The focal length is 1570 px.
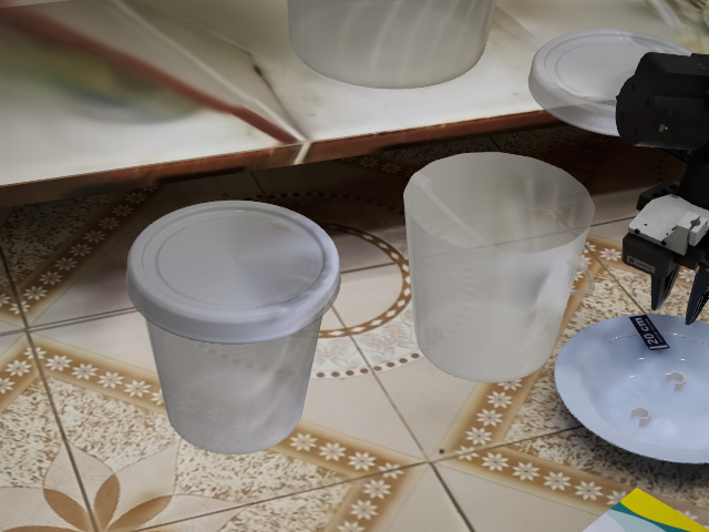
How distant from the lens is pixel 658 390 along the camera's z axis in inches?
54.53

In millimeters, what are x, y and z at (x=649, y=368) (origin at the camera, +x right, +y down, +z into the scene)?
(263, 91, 1403)

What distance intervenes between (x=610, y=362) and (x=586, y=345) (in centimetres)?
2.9

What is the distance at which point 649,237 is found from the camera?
1254mm

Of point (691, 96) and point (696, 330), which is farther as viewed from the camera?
point (696, 330)

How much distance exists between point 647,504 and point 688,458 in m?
0.155

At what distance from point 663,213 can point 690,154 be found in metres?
0.061

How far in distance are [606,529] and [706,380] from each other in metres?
0.329

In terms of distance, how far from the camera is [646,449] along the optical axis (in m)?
1.274

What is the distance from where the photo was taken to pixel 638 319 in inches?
55.80

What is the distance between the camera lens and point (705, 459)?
1.265m

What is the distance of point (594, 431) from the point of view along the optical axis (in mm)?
1287

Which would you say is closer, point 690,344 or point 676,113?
point 676,113

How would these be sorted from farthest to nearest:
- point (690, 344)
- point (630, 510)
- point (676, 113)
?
point (690, 344)
point (676, 113)
point (630, 510)

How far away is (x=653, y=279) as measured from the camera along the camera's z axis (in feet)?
4.408

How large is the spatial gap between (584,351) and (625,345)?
46 millimetres

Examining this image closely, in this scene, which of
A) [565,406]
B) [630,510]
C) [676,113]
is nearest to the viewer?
[630,510]

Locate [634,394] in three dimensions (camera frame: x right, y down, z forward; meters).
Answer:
(0.245, 0.112, 1.380)

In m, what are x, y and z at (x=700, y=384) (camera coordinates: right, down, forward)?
(0.306, 0.104, 1.390)

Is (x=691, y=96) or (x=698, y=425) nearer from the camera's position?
(x=691, y=96)

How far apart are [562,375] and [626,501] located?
0.236 meters

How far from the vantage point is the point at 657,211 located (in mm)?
1274

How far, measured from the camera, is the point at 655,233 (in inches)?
49.42
